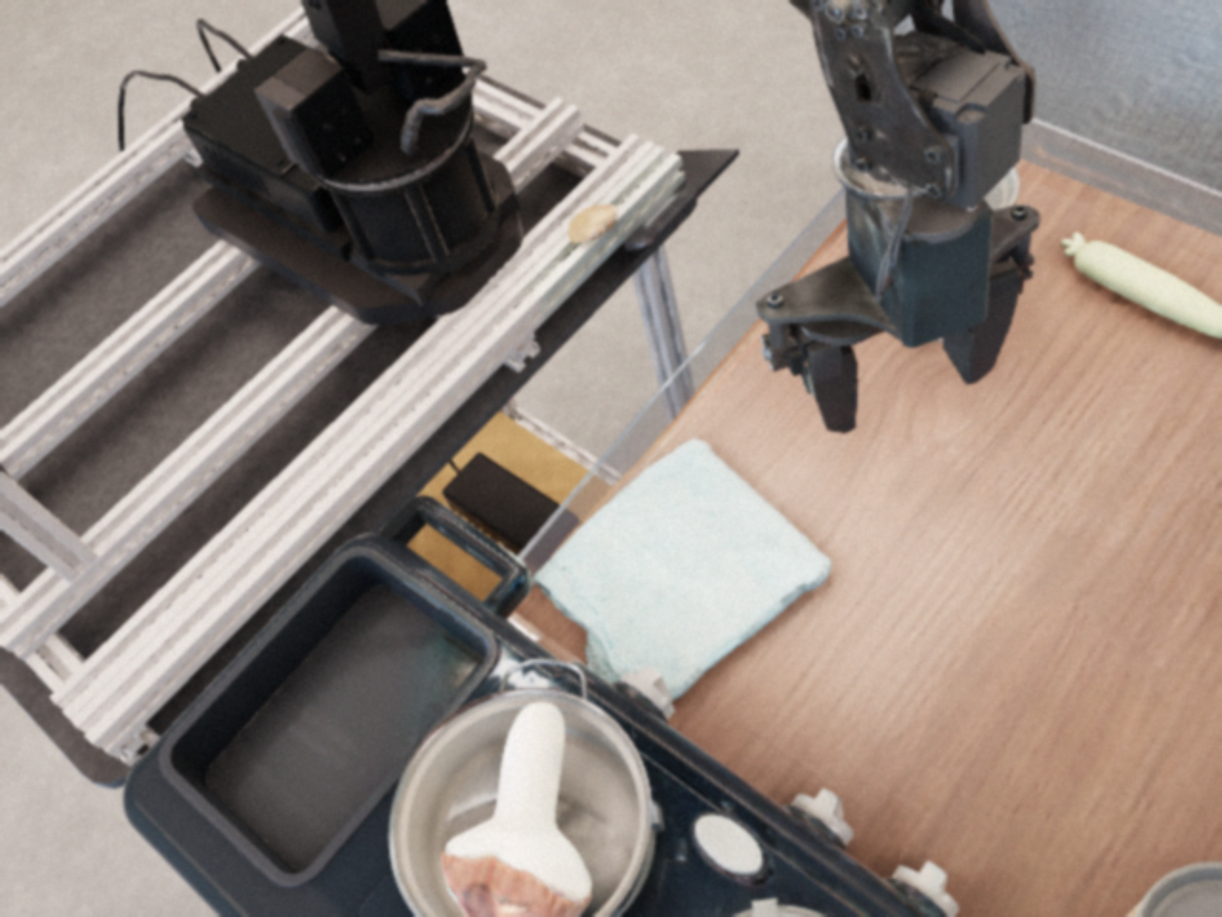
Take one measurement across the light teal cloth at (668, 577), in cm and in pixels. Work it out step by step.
Real size ≈ 11.2 cm
Edges: (586, 643), (766, 500)
Apparent size = sqrt((766 - 586)^2 + (643 - 500)^2) = 230 px
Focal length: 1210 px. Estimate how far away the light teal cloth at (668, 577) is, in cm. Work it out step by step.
Distance = focal length * real size / apparent size = 1210 * 11.2 / 230 = 58.9 cm
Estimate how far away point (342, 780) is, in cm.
54.7
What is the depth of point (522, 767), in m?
0.446
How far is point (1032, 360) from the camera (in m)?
0.616
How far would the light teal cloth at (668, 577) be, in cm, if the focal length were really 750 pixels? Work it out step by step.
Distance = focal length * real size / apparent size = 750 * 11.2 / 230 = 36.5 cm
